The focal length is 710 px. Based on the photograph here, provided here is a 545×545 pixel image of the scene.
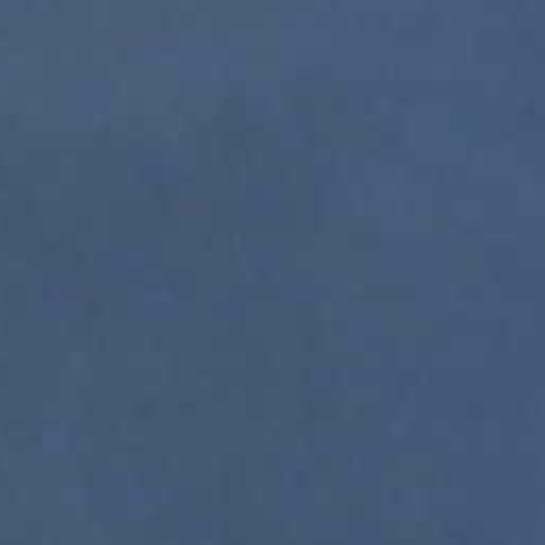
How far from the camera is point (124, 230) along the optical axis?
0.074m

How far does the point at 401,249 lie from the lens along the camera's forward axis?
0.229 ft

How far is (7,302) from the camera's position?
0.074 m

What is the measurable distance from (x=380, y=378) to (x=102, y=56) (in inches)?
1.89

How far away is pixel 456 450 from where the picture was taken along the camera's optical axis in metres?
0.065

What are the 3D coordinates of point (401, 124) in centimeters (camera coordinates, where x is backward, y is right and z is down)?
(-7.2, 1.3, -1.6)

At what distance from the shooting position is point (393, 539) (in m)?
0.064

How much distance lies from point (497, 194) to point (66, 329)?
0.154 ft

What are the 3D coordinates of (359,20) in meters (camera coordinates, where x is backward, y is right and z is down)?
(-0.075, 0.009, -0.028)

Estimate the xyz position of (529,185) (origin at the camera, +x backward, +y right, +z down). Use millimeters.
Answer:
(-69, 26, -9)

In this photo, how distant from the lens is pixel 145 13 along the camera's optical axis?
0.259ft

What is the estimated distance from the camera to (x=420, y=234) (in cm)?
7.0

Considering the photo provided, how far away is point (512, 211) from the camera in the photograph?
69 mm

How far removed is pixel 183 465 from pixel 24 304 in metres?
0.025

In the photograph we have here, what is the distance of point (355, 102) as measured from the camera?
7.3cm
